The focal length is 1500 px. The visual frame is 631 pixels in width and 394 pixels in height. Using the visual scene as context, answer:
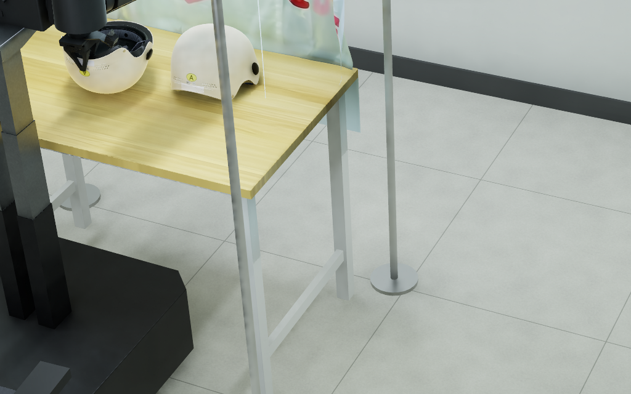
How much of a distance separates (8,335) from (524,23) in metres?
2.07

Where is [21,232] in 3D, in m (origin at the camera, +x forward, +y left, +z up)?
(3.721, 0.730, -0.088)

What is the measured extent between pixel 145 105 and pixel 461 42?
1.63 metres

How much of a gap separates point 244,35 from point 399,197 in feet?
3.41

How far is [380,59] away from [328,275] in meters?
1.37

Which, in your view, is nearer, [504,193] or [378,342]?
[378,342]

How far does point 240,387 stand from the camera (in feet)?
13.21

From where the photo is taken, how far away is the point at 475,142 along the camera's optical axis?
194.55 inches

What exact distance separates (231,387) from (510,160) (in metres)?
1.34

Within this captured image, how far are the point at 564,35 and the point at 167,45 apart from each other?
149.3 cm

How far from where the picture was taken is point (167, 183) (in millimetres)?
4838

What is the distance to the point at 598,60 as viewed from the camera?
16.124 feet

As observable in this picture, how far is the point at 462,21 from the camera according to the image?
5074mm

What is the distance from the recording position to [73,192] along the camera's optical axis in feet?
15.04

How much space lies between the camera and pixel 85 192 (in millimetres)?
4608

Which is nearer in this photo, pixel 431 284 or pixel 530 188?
pixel 431 284

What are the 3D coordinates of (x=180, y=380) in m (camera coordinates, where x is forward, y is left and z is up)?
(4.062, 0.365, -0.497)

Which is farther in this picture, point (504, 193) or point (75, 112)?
point (504, 193)

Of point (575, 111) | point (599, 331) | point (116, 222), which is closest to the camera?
point (599, 331)

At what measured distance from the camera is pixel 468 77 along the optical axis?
5173 mm

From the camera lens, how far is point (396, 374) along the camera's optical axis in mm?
4035

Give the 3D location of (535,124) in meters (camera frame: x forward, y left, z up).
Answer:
(5.014, -0.738, 0.245)

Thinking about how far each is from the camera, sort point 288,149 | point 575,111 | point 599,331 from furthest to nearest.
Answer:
1. point 575,111
2. point 599,331
3. point 288,149
